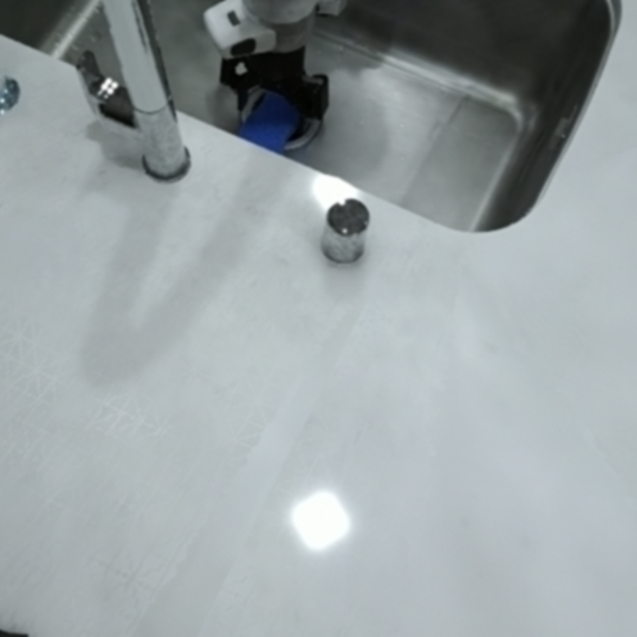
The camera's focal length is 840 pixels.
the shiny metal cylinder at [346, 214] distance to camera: 799 millimeters
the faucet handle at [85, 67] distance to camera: 795 millimeters
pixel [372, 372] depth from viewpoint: 811 millimeters
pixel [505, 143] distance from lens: 1197 millimeters
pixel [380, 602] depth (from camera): 729 millimeters
